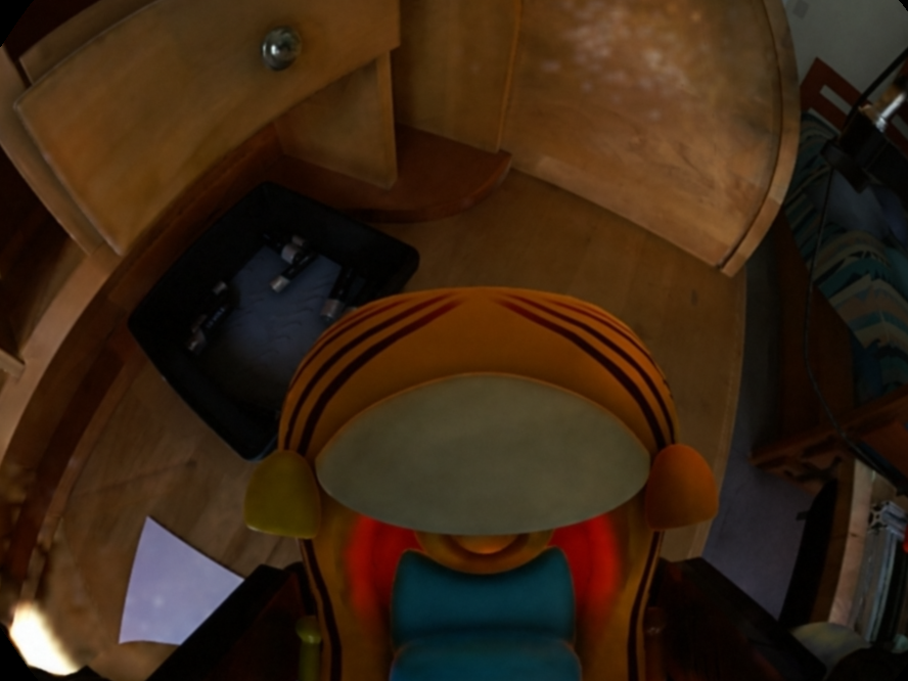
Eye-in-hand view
(1) How far past the fingertips, in the pointing direction, is the battery near (351,273)? A rough figure will do. Use a full sentence.
Solution: Looking down the gripper's axis, the fingertips are behind the battery near (351,273) by 21 cm.
(2) Question for the scene: gripper goes 1 cm ahead in its facing direction — is the small wooden drawer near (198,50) still beyond it? Answer yes or no.
Solution: Yes
(3) What move in the plane at right angles to the fingers makes the tool tip face the small wooden drawer head-on? A rough figure will do. Use a full sentence.
Solution: The end effector points straight at the small wooden drawer after shifting 11 cm to the left and 16 cm up.
(4) Compared with the jaws, is the battery near (351,273) on the left or the right? Use a full sentence.
Solution: To grasp the battery near (351,273), the jaws have to slide left.
